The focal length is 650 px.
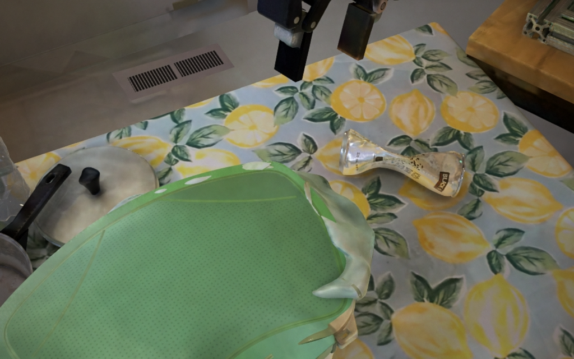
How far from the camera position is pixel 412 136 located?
85.9 cm

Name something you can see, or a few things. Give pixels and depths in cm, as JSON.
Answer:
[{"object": "bin liner bag", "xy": [356, 251], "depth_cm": 49.6}, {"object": "crushed can", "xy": [437, 179], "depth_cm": 75.1}]

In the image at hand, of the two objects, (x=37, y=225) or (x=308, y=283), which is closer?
(x=308, y=283)

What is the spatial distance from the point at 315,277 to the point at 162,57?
1730mm

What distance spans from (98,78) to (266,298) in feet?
5.659

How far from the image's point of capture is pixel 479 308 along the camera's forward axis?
27.91 inches

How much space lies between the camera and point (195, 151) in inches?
33.70

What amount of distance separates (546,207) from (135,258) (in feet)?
1.712

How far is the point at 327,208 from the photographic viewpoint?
1.727ft

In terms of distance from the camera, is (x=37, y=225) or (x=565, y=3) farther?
(x=565, y=3)

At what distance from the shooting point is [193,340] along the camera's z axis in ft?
1.439

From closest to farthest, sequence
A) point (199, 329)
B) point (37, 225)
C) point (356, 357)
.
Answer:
point (199, 329)
point (356, 357)
point (37, 225)

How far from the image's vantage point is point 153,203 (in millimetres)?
539

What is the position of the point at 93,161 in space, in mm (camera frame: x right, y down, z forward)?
(-243, -22, 817)

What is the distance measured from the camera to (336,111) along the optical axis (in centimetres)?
89.1

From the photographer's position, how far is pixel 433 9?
219.0 centimetres

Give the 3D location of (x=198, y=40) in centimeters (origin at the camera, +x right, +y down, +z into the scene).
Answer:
(-29.0, -45.7, 213.2)

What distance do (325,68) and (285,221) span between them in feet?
1.569
